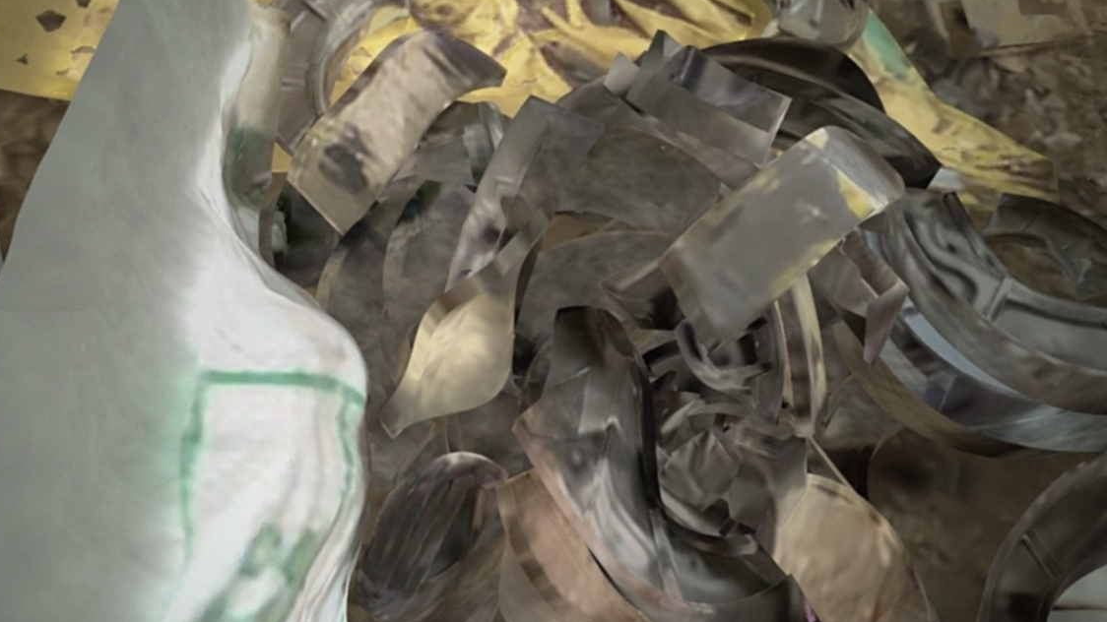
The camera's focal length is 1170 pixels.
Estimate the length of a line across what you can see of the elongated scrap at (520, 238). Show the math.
Actual span ≈ 10.7 cm
Edges: (443, 415), (576, 113)
Span in pixels = √((576 - 443)² + (415 - 113)²) = 330 px
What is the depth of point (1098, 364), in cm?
40.5
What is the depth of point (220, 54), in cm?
43.0
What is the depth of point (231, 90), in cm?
45.2
